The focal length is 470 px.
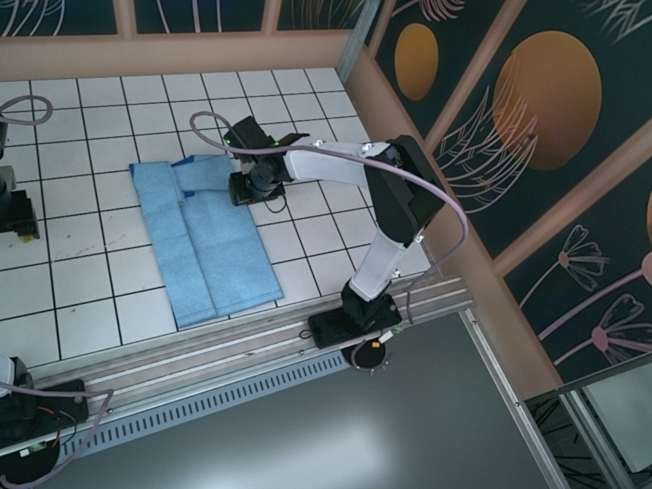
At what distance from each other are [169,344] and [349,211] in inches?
20.20

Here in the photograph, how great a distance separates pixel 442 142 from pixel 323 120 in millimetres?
348

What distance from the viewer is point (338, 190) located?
3.819 feet

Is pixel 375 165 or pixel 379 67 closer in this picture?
pixel 375 165

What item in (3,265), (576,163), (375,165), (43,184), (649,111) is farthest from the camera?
(43,184)

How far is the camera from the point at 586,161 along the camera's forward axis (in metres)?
0.774

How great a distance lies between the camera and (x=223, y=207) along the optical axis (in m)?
1.049

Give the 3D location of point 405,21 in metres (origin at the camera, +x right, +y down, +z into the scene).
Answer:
(0.193, -0.543, 1.138)

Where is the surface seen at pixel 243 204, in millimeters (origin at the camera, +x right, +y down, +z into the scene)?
(-169, -81, 953)

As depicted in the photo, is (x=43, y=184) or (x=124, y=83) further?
(x=124, y=83)

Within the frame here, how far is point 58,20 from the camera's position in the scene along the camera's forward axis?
101.7cm

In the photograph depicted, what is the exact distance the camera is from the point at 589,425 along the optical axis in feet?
3.416

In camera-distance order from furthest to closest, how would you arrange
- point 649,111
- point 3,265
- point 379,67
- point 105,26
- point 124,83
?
point 379,67 → point 124,83 → point 105,26 → point 3,265 → point 649,111

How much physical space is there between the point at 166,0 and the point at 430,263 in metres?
0.870

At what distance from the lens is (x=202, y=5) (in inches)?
43.60

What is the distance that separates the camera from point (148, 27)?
3.623ft

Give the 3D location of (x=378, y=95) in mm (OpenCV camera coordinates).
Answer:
(148, -418, 1312)

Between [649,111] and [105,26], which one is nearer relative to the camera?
[649,111]

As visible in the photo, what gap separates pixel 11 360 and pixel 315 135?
851 millimetres

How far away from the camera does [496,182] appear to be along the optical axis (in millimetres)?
967

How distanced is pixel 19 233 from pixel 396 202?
577 mm

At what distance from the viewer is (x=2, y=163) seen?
0.977 metres

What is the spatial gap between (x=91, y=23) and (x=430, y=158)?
0.845 meters
